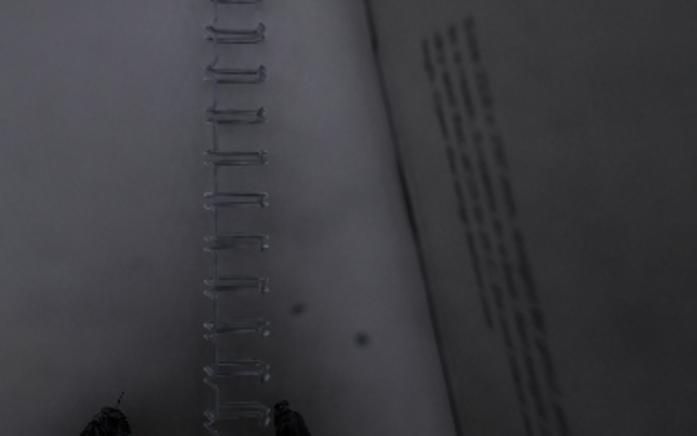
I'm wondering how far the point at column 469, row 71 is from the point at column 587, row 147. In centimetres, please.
2.4 cm
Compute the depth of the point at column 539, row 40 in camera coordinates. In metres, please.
0.067 m
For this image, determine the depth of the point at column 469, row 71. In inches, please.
3.2 in
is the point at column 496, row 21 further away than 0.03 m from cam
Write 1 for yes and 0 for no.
1
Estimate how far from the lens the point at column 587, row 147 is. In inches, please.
2.6 in
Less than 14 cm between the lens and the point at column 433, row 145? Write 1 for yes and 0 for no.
1
